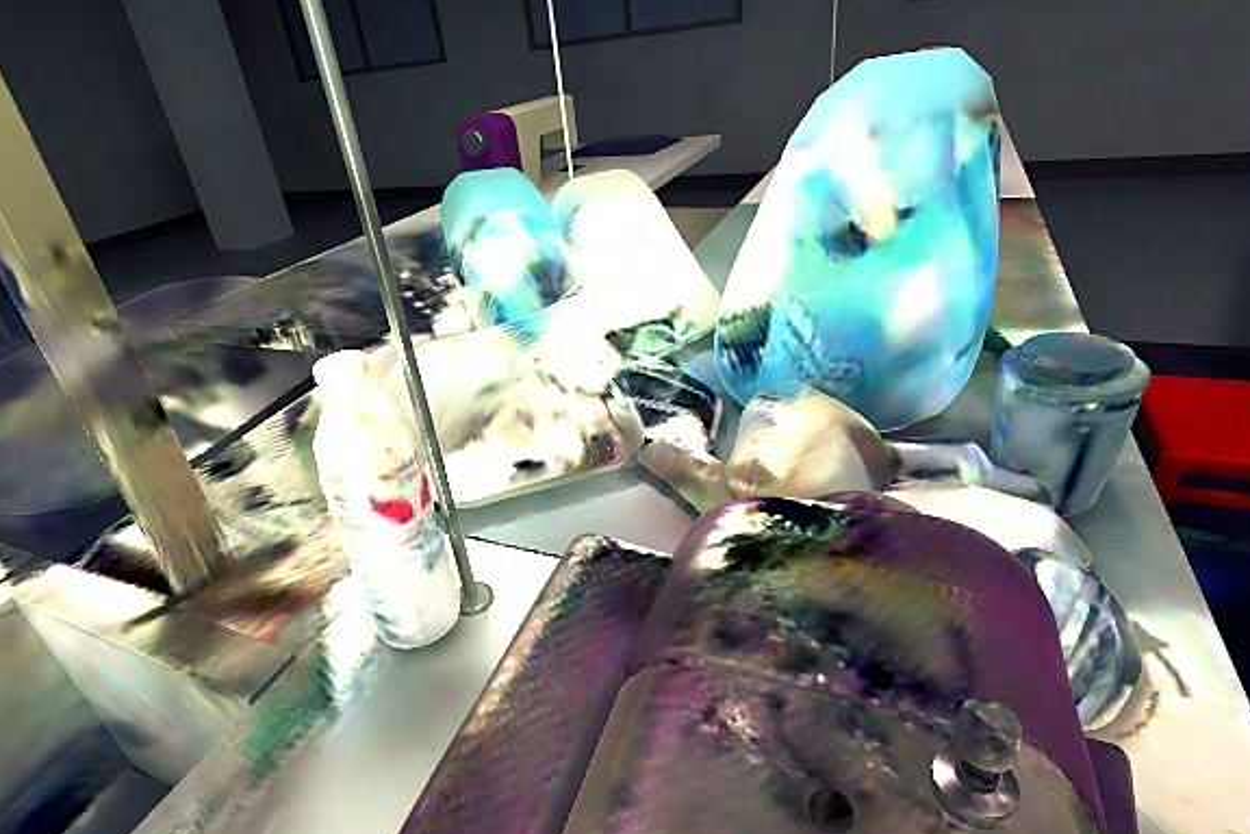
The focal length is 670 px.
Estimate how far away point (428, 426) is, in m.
0.434
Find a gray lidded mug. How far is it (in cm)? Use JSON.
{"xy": [1025, 446], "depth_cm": 49.9}
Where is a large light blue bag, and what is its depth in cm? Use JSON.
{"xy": [827, 309], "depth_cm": 57.6}
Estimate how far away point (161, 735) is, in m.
0.586
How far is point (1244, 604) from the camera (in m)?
0.576
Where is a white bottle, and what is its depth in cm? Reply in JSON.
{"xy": [383, 465], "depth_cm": 40.7}
